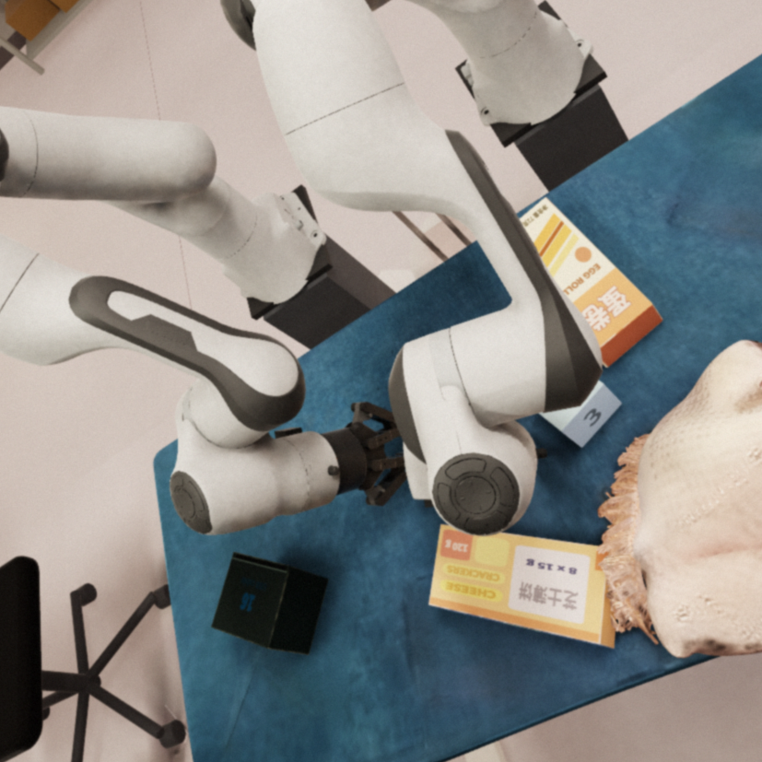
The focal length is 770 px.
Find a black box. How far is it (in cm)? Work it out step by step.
Position in the image: (263, 594)
Edge pixels: (222, 590), (317, 618)
Span in pixels = √((317 − 222)² + (618 − 590)²) = 99 px
Real span ≈ 13.2 cm
Depth = focal length × real span ÷ span in pixels = 770 × 13.2 ÷ 99 = 102.7 cm
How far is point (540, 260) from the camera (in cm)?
63.9
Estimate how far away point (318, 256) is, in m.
1.298
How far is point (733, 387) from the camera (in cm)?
76.6
